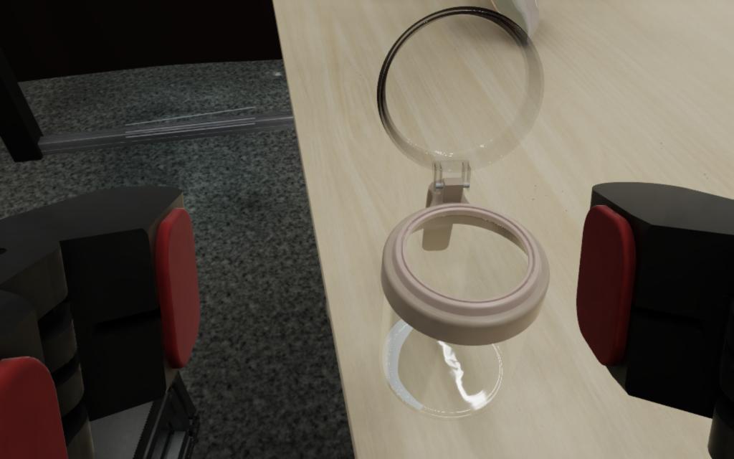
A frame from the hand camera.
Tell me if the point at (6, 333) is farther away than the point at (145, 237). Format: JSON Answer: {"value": false}
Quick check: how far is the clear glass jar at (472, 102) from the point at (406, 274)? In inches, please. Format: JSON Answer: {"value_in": 3.8}
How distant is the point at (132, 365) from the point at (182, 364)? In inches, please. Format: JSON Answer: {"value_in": 0.5}
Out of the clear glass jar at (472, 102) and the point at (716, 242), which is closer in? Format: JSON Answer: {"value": "point at (716, 242)"}
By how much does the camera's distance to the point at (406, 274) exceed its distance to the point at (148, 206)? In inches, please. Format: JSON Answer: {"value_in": 4.7}
